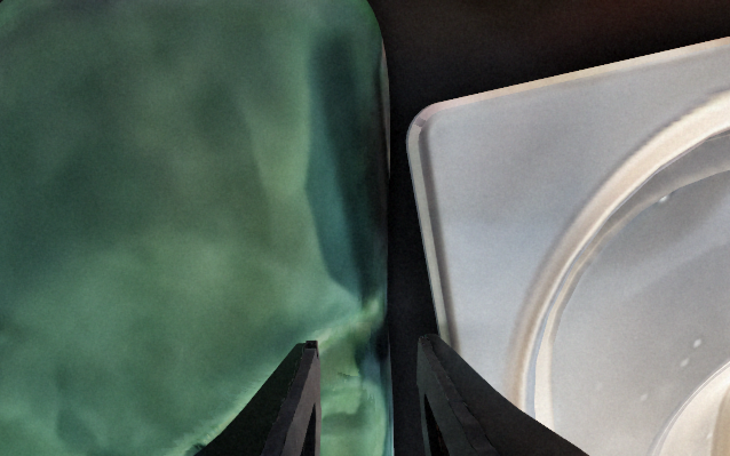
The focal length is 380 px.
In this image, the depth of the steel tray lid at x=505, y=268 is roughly 10cm.
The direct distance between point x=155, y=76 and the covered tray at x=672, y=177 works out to 14cm.
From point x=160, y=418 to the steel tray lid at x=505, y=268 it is 11cm.
